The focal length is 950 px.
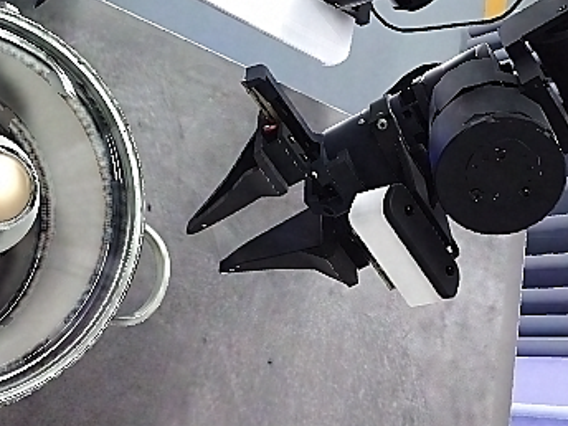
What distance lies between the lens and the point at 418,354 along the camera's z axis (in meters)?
0.967

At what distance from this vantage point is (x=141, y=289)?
774 mm

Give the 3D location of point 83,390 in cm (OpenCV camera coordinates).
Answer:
(-15.1, 13.3, 73.6)

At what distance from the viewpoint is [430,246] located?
0.477 meters

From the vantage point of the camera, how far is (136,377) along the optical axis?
2.510ft

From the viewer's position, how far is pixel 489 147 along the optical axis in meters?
0.437

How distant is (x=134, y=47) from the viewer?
79.0 centimetres

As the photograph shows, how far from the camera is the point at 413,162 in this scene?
0.503 metres

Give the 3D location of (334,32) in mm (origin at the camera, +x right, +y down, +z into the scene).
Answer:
(50, -179, 933)

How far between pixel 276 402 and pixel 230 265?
0.997 ft

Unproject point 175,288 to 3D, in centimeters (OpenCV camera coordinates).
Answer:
(-8.9, 6.1, 79.5)

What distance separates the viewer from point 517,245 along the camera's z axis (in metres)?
1.086

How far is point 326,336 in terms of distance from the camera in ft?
2.928
